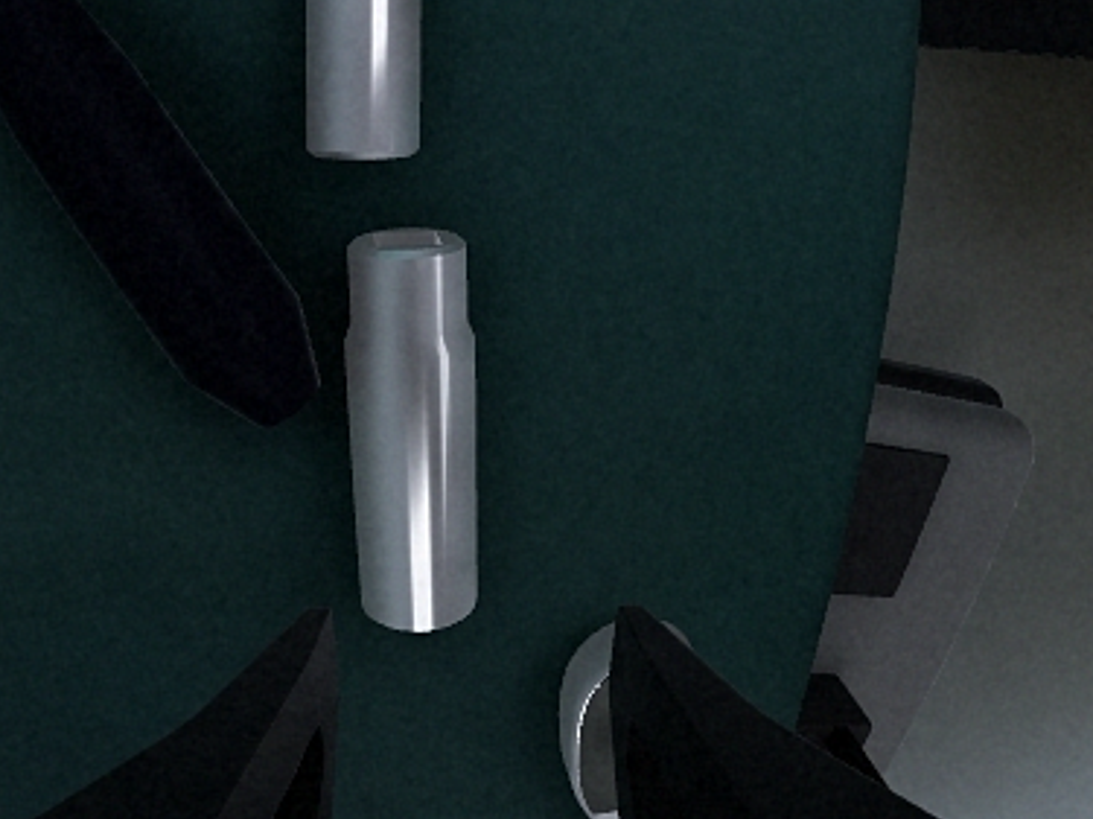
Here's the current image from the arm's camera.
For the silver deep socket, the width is 0.8in.
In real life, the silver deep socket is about 2.6in long.
